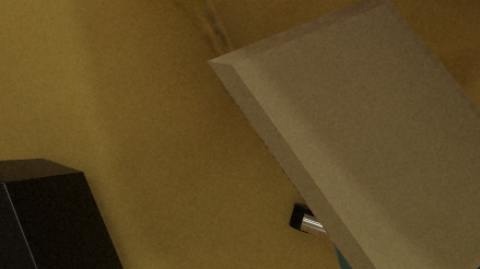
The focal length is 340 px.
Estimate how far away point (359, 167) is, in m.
0.148
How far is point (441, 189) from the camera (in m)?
0.148
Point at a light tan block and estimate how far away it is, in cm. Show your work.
Position in the image: (320, 120)
Edge pixels: (281, 31), (477, 267)
Size in the image = √((477 - 281)² + (267 - 31)²) = 307 px
Actual size ≈ 13.4 cm
Distance from the camera = focal length × actual size / size in the image = 340 × 13.4 / 307 = 14.8 cm
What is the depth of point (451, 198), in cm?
14.7
